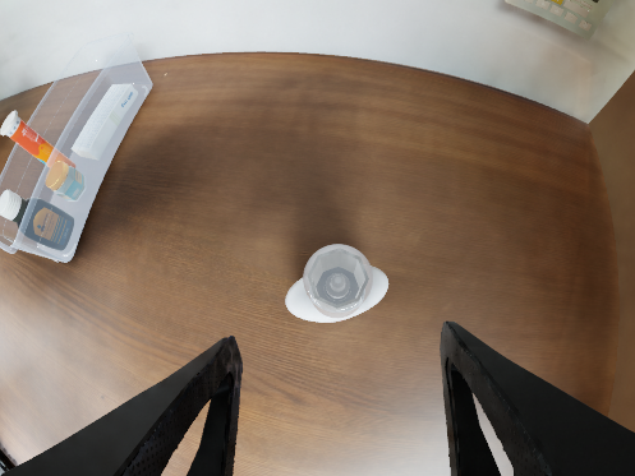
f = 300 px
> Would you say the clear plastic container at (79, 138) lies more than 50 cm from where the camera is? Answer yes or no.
No
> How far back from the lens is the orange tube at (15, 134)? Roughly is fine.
21 cm
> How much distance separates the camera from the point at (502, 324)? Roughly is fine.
24 cm
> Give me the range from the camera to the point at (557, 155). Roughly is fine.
30 cm
